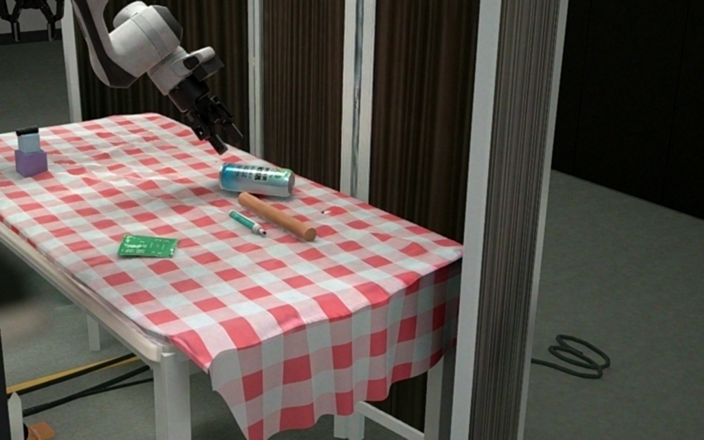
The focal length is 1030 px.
Q: Measure how far the white marker located at <257, 227> and the brown wooden rod located at <258, 205> are from each other. (in m) No need to be exact. Answer in a sentence.
A: The distance of the white marker located at <257, 227> from the brown wooden rod located at <258, 205> is about 0.1m.
Q: Which sits in front relative to the camera, point <263, 302> or the brown wooden rod located at <258, 205>? Answer in a sentence.
A: The nearer to the camera, of point <263, 302> and the brown wooden rod located at <258, 205>, is point <263, 302>.
Q: How far does the camera sit from the purple cube located at <40, 163> in m? No need to be exact. Tell me briefly.
A: The depth of the purple cube located at <40, 163> is 2.2m.
Q: Between point <88, 184> and the green flat packet located at <144, 244>, which is at greater depth? Answer in a sentence.
A: Depth comparison of point <88, 184> and the green flat packet located at <144, 244>: the farther is point <88, 184>.
Q: What's the z-distance of point <256, 194> from the camera in m? No need to be exact. Tell me briefly.
A: Point <256, 194> sits 2.1m from the camera.
Q: camera to point <59, 223> distance pls
(in m) No need to be exact. Tell me briefly.
A: The z-distance from the camera to point <59, 223> is 1.9m.
Q: Find the depth of the white marker located at <257, 227>. (in m) No need to be exact. Answer in a sentence.
A: Relative to the camera, the white marker located at <257, 227> sits at a depth of 1.9m.
